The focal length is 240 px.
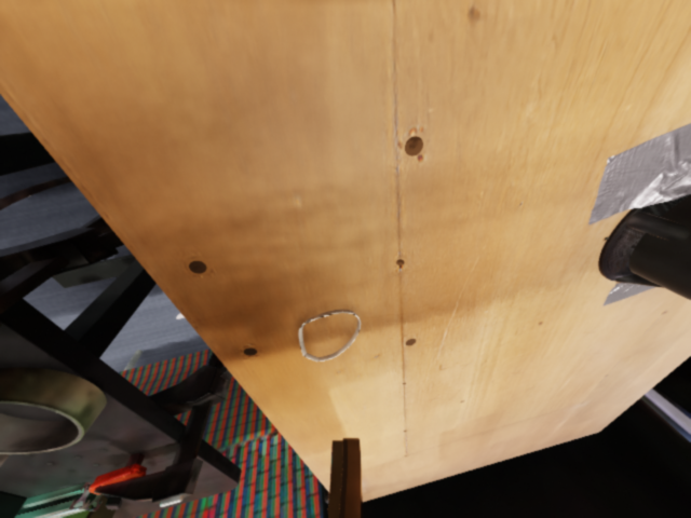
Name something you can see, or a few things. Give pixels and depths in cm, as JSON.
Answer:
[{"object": "tape roll", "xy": [66, 403], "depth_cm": 17.1}]

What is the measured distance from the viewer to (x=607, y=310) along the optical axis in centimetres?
23.7

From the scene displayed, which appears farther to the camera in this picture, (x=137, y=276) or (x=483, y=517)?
(x=137, y=276)

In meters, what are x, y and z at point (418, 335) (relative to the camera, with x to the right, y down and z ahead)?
(0.063, 0.066, 0.203)

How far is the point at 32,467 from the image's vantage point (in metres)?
0.242

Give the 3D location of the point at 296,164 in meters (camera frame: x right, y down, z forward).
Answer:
(-0.023, -0.044, 0.111)

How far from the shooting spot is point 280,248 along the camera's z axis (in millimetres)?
133

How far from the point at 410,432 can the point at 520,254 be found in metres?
0.290

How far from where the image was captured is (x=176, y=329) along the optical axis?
4.115 feet

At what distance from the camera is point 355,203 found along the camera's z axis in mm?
127

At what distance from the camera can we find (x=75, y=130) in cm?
9.0

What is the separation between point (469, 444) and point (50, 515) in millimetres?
559

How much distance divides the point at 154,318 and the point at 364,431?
1.338 m

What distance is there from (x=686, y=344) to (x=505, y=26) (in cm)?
51.7

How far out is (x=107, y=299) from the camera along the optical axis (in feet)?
2.248

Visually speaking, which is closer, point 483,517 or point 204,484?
point 204,484

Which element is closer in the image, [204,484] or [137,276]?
[204,484]

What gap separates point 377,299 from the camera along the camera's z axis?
170mm
